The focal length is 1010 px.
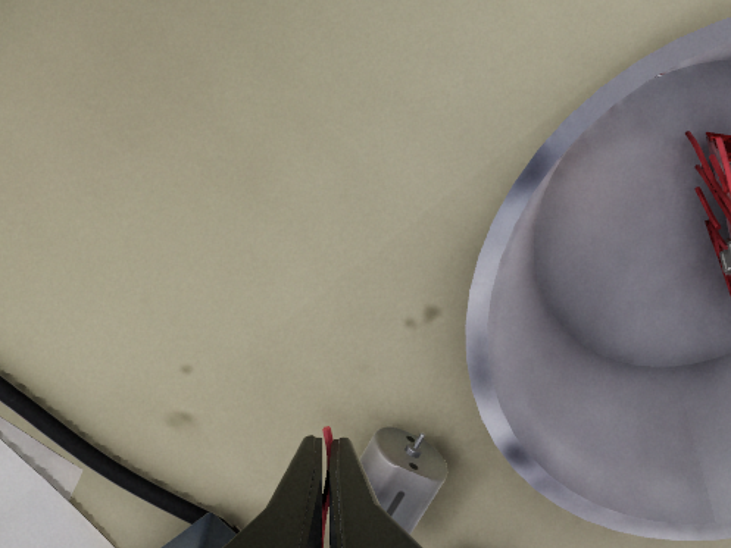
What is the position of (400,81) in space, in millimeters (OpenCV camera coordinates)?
(9, -49, 261)

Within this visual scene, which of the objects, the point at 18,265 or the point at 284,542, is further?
the point at 18,265

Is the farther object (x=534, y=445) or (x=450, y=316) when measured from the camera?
(x=450, y=316)

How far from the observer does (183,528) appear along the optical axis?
1.034ft

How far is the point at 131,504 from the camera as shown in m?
0.31

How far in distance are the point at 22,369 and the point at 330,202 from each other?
104mm

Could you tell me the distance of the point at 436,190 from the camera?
272 millimetres

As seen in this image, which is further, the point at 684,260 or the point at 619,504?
the point at 684,260

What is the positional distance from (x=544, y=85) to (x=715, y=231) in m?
0.06

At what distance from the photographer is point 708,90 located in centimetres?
25.7

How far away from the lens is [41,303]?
28.6 cm

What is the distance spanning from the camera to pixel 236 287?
28.3 centimetres

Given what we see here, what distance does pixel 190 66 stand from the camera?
0.852 ft

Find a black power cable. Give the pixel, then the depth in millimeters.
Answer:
(3, 385), 290 millimeters

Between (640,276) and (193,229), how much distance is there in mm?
122

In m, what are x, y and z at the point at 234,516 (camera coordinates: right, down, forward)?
(-0.041, 0.075, 0.313)

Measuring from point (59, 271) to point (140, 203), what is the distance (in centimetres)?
3.2

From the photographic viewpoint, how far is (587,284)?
278mm
